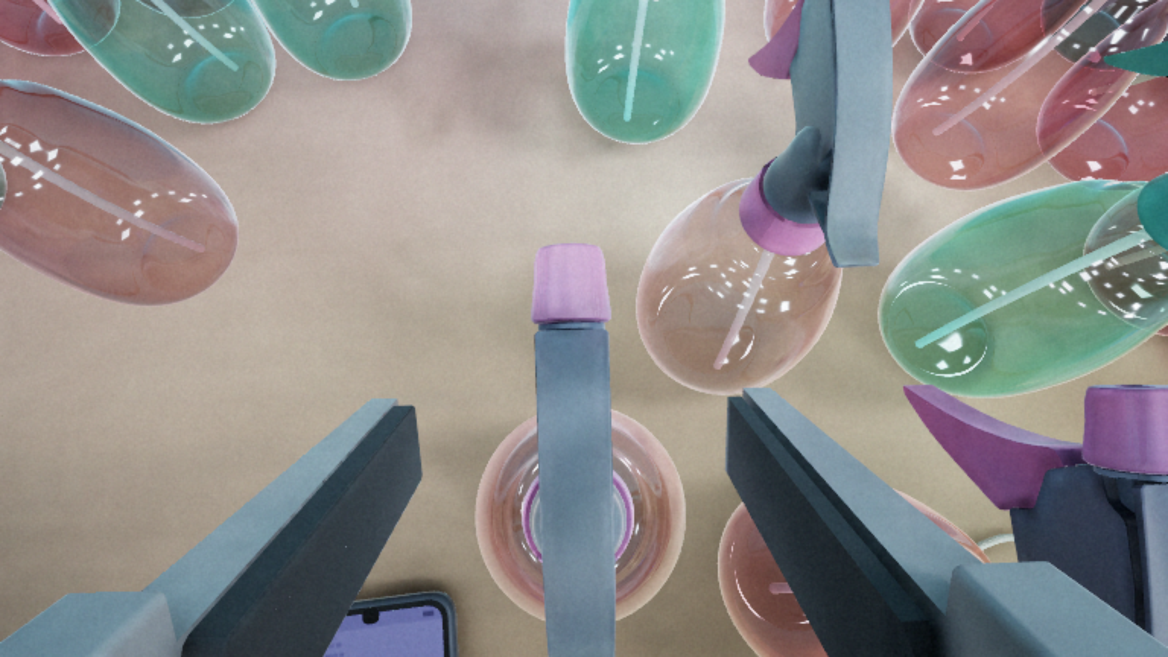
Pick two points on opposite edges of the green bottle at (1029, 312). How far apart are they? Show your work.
True size: about 8.1 cm
Opposite edges: (998, 200), (1050, 385)
Size in the image = sqrt((1050 - 998)^2 + (385 - 200)^2) = 192 px
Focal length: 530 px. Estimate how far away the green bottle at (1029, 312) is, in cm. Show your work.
Distance from the camera = focal length * true size / size in the image = 530 * 8.1 / 192 = 22.4 cm
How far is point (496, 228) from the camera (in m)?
0.318
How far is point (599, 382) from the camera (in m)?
0.098
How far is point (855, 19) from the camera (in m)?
0.127
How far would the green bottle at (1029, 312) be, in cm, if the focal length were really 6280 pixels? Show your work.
Distance from the camera = focal length * true size / size in the image = 6280 * 8.1 / 192 = 264.9 cm
